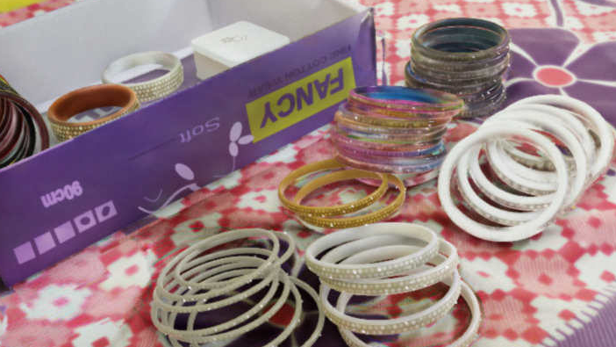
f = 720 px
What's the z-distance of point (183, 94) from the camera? around 41.6 cm
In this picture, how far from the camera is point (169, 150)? around 42.4 cm
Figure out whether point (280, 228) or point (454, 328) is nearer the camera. point (454, 328)
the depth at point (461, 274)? around 36.7 cm
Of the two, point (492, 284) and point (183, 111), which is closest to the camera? point (492, 284)
